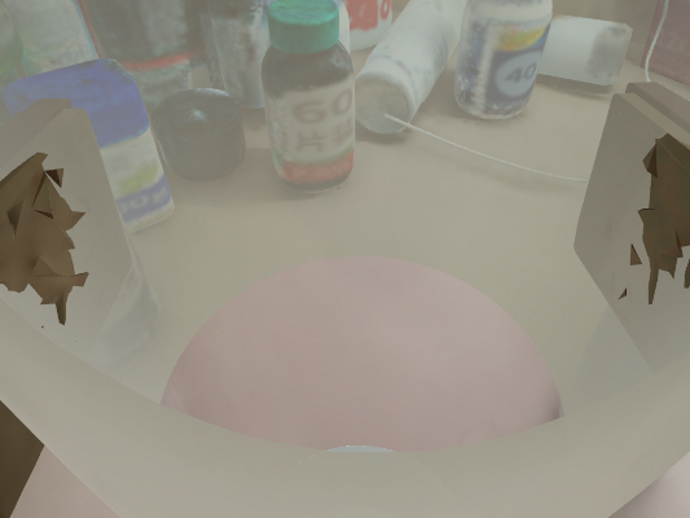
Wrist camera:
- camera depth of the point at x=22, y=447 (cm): 4.8
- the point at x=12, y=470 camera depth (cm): 4.6
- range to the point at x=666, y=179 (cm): 5.4
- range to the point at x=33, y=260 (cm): 5.1
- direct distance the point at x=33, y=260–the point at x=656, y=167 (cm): 6.1
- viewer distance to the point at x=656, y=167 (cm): 5.5
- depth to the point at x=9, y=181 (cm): 4.8
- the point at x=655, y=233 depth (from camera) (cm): 5.6
